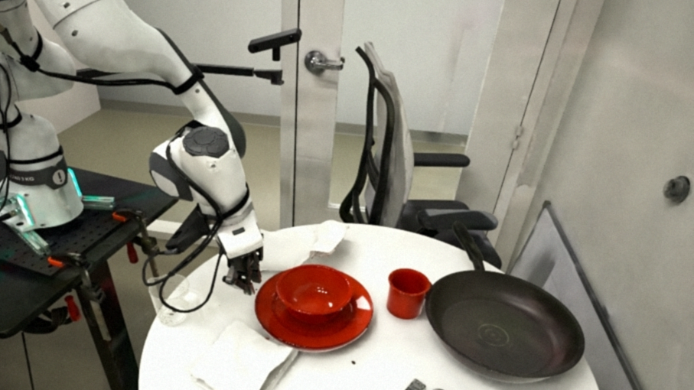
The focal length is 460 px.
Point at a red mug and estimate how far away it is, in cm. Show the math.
Pixel: (412, 285)
Opposite edges: (395, 316), (414, 269)
Apparent size = √((414 - 395)² + (316 - 269)²) = 51 px
Physical size ≈ 11.5 cm
Depth = focal length × physical size / apparent size = 460 × 11.5 / 51 = 103.7 cm
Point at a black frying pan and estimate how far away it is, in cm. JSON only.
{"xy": [483, 313], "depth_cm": 104.4}
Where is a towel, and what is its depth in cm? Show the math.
Pixel: (242, 352)
Opposite edges: (214, 344), (274, 386)
Apparent size = √((274 - 214)² + (386 - 344)²) = 73 px
Physical size ≈ 15.1 cm
Depth = focal length × physical size / apparent size = 460 × 15.1 / 73 = 95.2 cm
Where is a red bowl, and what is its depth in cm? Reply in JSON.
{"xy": [324, 294], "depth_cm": 105.2}
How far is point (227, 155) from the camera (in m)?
0.683
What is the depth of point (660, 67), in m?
1.184
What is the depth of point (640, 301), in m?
1.132
